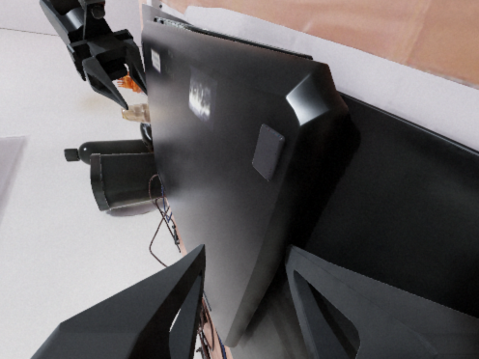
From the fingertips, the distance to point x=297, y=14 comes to 0.12 meters.
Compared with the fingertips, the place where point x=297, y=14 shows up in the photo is higher.
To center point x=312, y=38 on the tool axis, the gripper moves 0.03 meters right and 0.11 meters up.
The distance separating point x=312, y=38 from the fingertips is 0.11 meters.
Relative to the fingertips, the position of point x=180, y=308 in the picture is lower.
